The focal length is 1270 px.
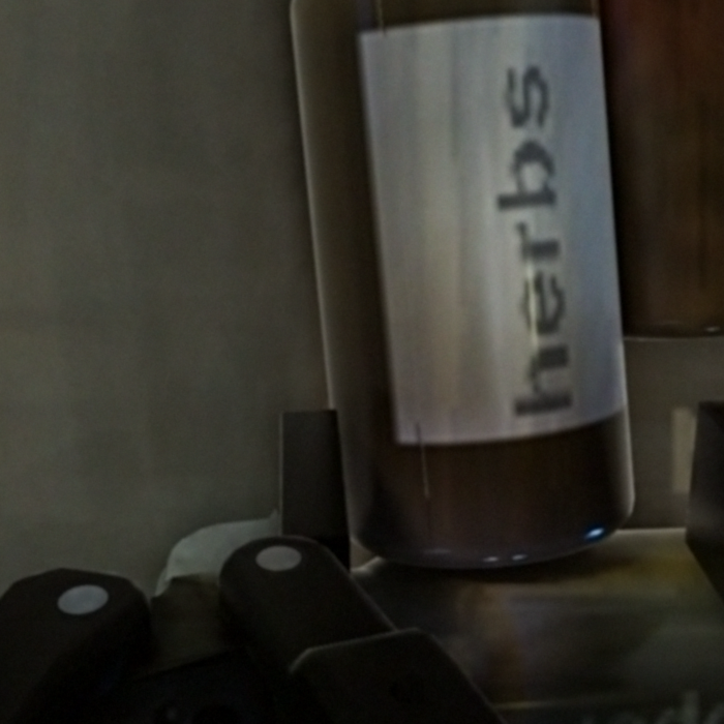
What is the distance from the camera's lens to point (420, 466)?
0.163 metres

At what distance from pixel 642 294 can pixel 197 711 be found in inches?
3.51

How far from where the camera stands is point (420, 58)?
0.154 meters

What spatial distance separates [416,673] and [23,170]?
0.108m

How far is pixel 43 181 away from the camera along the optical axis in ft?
0.586

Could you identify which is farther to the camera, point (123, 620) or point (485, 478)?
point (485, 478)

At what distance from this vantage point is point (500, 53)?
0.154m

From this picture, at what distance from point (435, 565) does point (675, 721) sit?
0.040 m

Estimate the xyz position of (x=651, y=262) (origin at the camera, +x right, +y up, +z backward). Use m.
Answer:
(0.040, 0.014, -0.174)

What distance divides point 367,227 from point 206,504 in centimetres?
5.4

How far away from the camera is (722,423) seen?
0.161 metres

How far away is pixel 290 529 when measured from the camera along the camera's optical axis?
5.29 inches

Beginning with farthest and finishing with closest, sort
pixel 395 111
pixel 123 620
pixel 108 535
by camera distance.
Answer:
pixel 108 535, pixel 395 111, pixel 123 620

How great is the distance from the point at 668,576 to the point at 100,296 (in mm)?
91

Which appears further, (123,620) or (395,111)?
(395,111)

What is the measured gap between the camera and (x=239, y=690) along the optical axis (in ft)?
0.393

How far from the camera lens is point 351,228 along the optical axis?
0.536ft

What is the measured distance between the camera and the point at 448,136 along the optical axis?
0.510 ft

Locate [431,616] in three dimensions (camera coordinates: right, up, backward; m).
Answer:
(0.009, -0.034, -0.169)

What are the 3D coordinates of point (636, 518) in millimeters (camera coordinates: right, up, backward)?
(47, -27, -217)

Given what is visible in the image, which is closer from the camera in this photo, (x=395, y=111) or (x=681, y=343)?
(x=395, y=111)

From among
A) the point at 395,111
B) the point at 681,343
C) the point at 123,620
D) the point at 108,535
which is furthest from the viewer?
the point at 681,343
